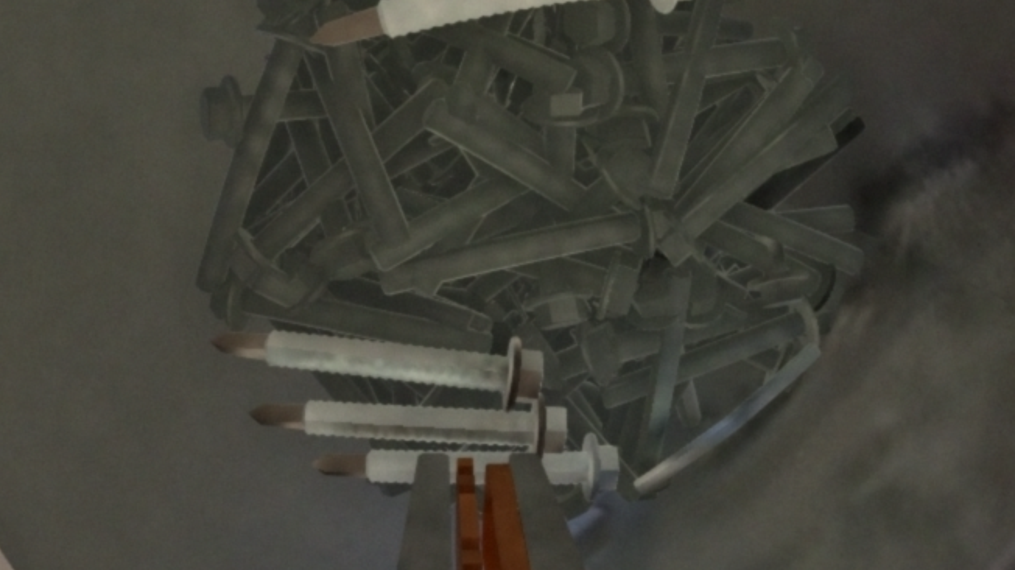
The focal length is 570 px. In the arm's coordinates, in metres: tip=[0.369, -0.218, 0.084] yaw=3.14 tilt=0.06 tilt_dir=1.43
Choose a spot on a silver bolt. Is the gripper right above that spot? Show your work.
Silver bolt: at (430, 363)
Going straight down, the gripper lands at: (470, 416)
Gap right in the image ≈ -0.007 m
Gap up in the image ≈ 0.011 m
Image right, in the arm's axes = (cos(yaw), sin(yaw)) = (cos(3.14), sin(3.14)) = (-1.000, 0.002)
Image up, in the arm's axes = (-sin(yaw), cos(yaw)) = (-0.002, -1.000)
Move = gap right × image right + gap up × image up = -0.007 × (-1.000, 0.002) + 0.011 × (-0.002, -1.000) = (0.007, -0.011) m
New position = tip + move = (0.369, -0.218) + (0.007, -0.011) = (0.376, -0.229) m
Distance to move = √(0.007² + (-0.011)²) = 0.013 m
Lined up (within 0.02 m)? 0.013 < 0.02, so yes
